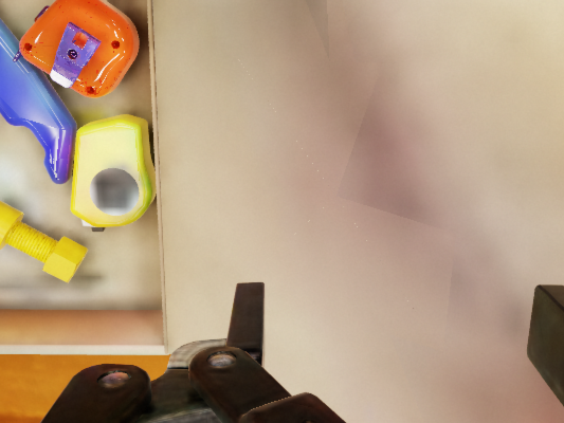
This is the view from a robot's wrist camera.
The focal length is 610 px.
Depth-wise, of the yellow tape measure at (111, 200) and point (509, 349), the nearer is point (509, 349).
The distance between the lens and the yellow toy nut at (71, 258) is 39.9 cm.
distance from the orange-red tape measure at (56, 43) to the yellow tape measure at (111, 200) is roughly 9.7 cm
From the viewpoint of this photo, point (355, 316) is 29.6 cm away.
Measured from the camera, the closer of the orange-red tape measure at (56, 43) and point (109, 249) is the orange-red tape measure at (56, 43).
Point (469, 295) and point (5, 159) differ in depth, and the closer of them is point (469, 295).
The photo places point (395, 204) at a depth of 26.9 cm.
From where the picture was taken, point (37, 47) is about 35.0 cm away.
